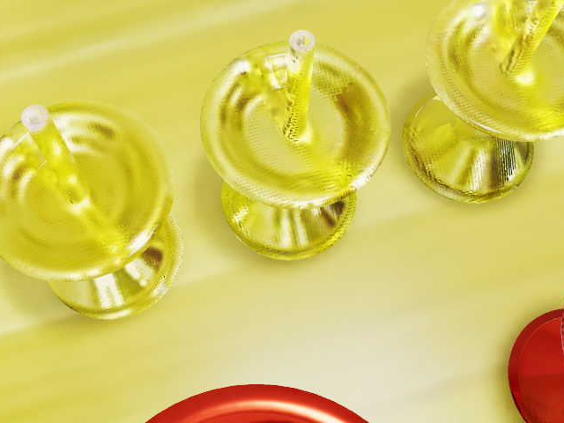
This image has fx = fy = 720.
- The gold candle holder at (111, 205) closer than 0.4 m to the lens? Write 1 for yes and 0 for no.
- 1
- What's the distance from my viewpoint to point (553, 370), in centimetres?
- 30.4 cm.
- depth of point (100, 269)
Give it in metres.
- 0.253 m.
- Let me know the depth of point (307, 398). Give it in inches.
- 5.7 in.
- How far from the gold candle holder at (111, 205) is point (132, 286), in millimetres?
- 60 mm.
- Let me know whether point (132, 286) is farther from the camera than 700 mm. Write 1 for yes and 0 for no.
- 0
